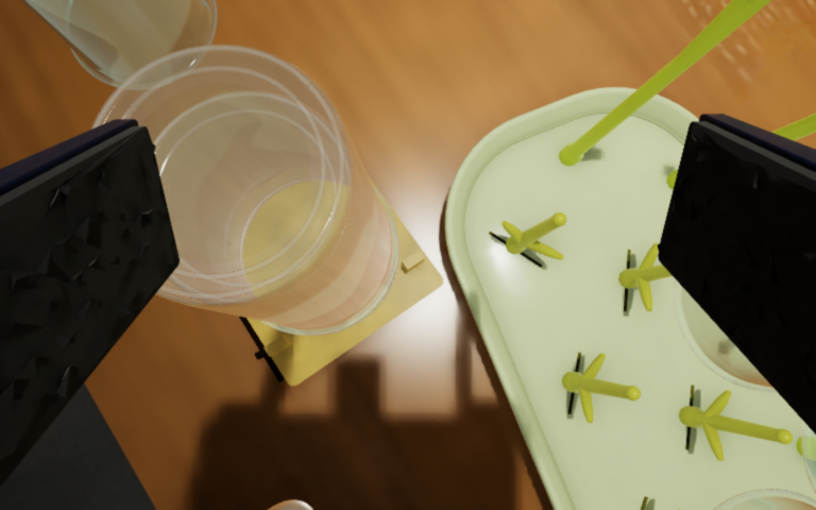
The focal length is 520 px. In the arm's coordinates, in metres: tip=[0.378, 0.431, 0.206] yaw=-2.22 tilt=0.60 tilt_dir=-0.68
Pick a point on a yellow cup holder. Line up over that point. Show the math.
Yellow cup holder: at (400, 298)
Going straight down, the gripper lands at: (405, 282)
Error right in the image: about -0.003 m
Error up in the image: about -0.010 m
Image right, in the arm's axes = (cos(yaw), sin(yaw)) = (cos(-2.22), sin(-2.22)) = (-0.605, -0.797)
Image up, in the arm's axes = (-sin(yaw), cos(yaw)) = (0.797, -0.605)
Move = error right * image right + error up * image up = -0.003 * (-0.605, -0.797) + (-0.010) * (0.797, -0.605) = (-0.006, 0.008) m
New position = tip + move = (0.378, 0.431) + (-0.006, 0.008) = (0.372, 0.439) m
Distance to move = sqrt((-0.006)^2 + 0.008^2) = 0.010 m
Lined up to begin with (within 0.02 m)? 0.010 < 0.02, so yes
